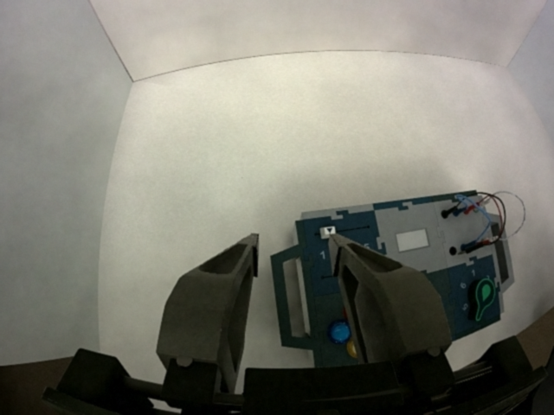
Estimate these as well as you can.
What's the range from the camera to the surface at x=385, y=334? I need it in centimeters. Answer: 7.4 centimeters.
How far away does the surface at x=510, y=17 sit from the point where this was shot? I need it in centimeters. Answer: 40.5 centimeters.
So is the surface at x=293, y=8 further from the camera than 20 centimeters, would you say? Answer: Yes.
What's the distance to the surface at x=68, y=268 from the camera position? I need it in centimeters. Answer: 32.3 centimeters.
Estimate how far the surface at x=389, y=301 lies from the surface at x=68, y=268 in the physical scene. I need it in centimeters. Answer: 43.9 centimeters.
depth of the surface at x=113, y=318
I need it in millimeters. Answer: 380 millimeters.
